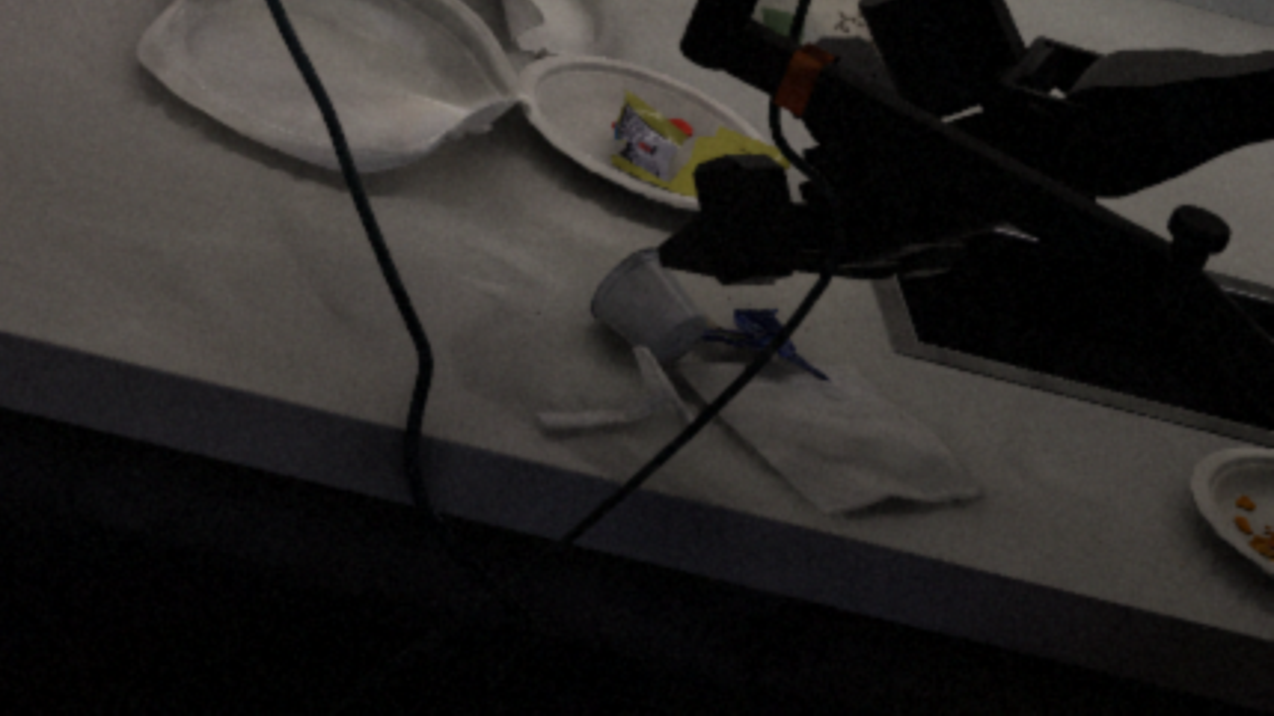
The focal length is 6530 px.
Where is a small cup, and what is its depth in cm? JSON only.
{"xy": [642, 319], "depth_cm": 330.3}
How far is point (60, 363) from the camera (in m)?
3.133
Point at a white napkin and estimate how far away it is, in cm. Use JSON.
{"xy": [785, 408], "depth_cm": 331.9}
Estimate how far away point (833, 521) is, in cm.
323.9
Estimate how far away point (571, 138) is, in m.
3.507
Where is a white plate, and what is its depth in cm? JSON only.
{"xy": [1257, 482], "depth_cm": 341.9}
